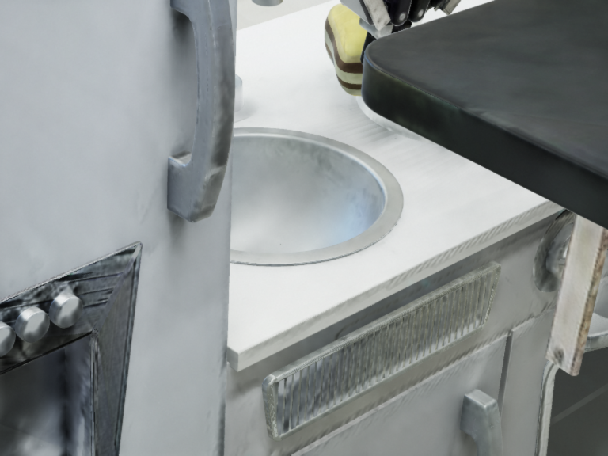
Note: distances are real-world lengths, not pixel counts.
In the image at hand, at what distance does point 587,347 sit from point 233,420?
1.013 ft

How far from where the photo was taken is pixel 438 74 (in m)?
0.47

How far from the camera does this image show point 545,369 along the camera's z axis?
1.03 metres

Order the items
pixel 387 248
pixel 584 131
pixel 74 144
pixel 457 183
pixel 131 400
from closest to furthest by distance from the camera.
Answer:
pixel 584 131 < pixel 74 144 < pixel 131 400 < pixel 387 248 < pixel 457 183

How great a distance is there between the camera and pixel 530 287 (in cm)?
98.4

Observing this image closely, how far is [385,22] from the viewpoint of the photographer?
35.32 inches

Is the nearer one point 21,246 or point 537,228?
point 21,246

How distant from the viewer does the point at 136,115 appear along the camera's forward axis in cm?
67.8

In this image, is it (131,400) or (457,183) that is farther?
(457,183)

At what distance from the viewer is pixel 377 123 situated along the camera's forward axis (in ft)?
3.35

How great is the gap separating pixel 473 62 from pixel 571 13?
0.190ft

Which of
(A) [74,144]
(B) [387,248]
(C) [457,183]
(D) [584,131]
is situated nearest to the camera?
(D) [584,131]

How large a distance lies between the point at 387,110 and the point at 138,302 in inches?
10.90

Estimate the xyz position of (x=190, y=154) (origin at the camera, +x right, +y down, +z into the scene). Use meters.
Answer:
(-0.051, -0.033, 0.705)

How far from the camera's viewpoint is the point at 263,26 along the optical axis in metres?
1.15

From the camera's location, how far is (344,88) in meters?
0.99

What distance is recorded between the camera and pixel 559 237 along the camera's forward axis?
97.7cm

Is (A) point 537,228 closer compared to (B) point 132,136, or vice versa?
(B) point 132,136

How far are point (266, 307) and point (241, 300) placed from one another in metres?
0.01

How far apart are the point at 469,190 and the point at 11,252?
368 millimetres

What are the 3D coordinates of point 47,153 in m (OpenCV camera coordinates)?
(-0.106, -0.031, 0.649)

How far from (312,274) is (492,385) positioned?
0.639 ft

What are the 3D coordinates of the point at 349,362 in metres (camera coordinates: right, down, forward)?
(0.025, 0.073, 0.864)
